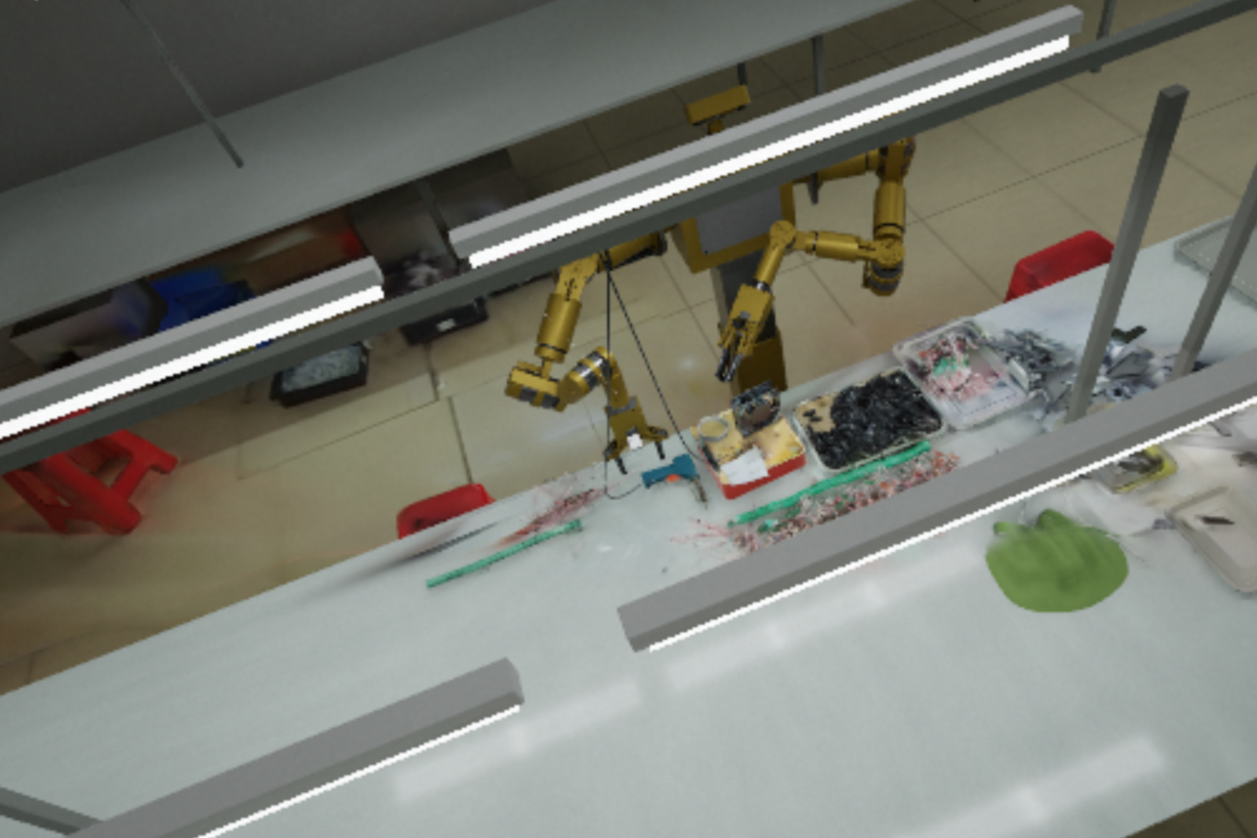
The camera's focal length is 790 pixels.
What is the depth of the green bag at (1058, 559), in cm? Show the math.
Actual size ≈ 28.8 cm
Edge pixels: (994, 579), (1116, 542)
Size in pixels = √((1116 − 994)² + (579 − 542)²) = 127 px
Distance = focal length × actual size ÷ size in pixels = 790 × 28.8 ÷ 127 = 179.1 cm
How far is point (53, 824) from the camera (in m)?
1.393
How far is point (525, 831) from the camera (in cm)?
162.0
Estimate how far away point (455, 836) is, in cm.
163.9
